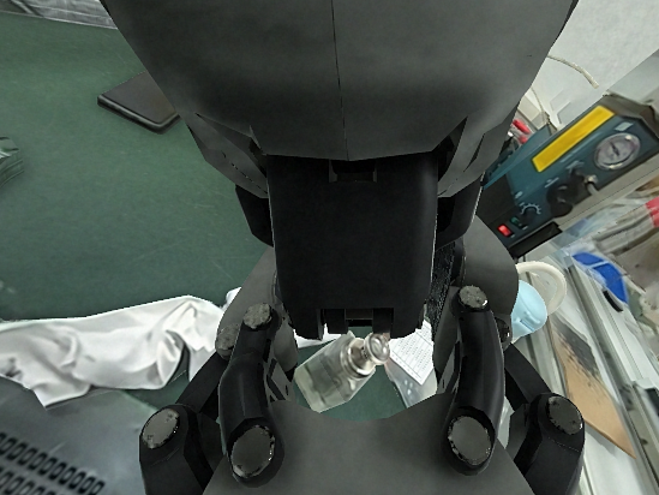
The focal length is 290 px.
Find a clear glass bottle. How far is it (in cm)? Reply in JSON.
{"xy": [329, 392], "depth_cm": 26.5}
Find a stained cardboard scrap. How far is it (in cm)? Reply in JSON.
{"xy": [575, 358], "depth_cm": 37.8}
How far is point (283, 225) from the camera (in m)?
0.039
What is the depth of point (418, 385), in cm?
33.6
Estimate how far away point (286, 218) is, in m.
0.039
